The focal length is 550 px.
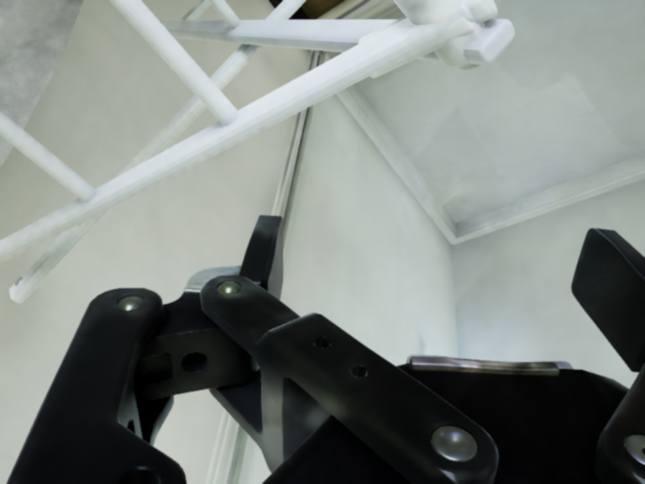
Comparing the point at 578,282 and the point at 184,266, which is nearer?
the point at 578,282

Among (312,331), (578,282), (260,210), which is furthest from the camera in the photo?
(260,210)

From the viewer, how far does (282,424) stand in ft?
0.32

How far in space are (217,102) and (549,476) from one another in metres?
0.22

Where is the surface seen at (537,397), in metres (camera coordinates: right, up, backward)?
(0.035, -0.026, -0.091)

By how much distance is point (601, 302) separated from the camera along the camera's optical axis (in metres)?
0.14

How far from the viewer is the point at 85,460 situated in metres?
0.07

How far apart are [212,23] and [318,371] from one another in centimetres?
44.1

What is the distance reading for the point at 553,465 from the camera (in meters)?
0.08

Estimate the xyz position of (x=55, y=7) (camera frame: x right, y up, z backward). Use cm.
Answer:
(-27.5, 24.3, -56.9)

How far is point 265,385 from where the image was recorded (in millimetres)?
98

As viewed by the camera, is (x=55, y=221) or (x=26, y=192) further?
(x=26, y=192)

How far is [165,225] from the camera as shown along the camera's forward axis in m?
0.71

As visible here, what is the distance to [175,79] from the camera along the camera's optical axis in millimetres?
822

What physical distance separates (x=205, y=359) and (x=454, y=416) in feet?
0.19

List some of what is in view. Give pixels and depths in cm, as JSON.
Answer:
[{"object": "drying rack", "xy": [374, 51], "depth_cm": 22.1}]

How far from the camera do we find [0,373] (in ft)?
1.58

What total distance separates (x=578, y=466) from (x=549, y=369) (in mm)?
20
